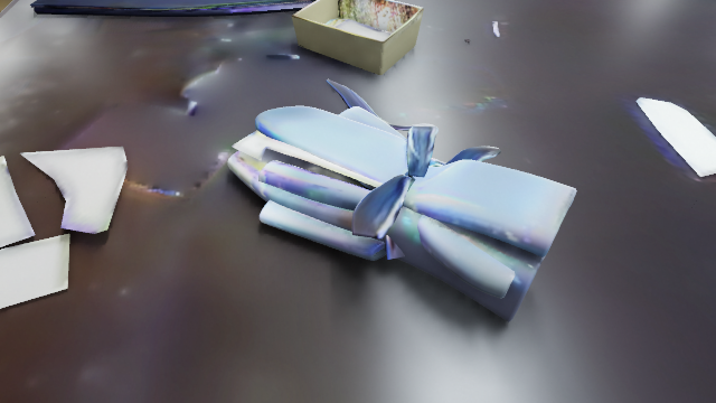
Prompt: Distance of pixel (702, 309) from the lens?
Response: 0.338 m

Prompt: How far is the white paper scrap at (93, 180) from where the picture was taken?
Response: 0.424 m

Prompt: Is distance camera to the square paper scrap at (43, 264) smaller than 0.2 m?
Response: no

